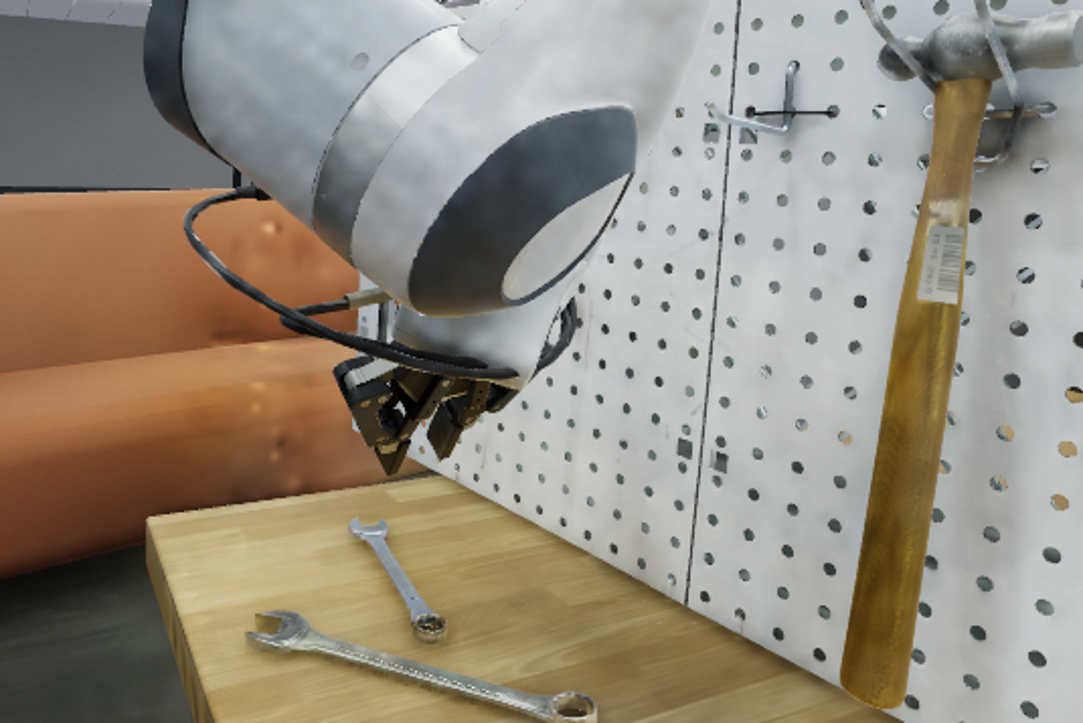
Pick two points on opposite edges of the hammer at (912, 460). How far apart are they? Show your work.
Physical span ≈ 30.8 cm
Opposite edges: (890, 708), (953, 16)
Span in the image = √((953 - 890)² + (708 - 16)²) = 695 px
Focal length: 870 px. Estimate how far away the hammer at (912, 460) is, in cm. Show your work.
Depth = focal length × physical span / span in the image = 870 × 30.8 / 695 = 38.6 cm
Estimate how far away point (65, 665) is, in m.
1.700
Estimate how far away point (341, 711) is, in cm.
45.4
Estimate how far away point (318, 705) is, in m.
0.458
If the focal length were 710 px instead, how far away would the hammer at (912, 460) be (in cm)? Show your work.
Depth = focal length × physical span / span in the image = 710 × 30.8 / 695 = 31.5 cm
